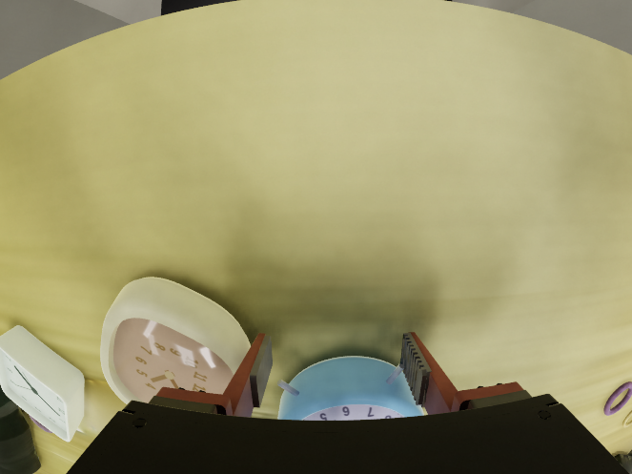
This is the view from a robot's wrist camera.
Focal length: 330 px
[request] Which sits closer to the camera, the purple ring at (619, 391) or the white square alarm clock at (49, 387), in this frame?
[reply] The white square alarm clock
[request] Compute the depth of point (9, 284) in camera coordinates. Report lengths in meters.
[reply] 0.181 m
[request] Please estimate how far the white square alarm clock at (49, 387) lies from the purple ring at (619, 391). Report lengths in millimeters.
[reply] 494 mm
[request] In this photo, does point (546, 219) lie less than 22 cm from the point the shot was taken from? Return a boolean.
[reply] True
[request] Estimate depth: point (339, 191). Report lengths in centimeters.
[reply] 15.3 cm
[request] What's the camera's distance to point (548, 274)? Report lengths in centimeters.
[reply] 16.3 cm
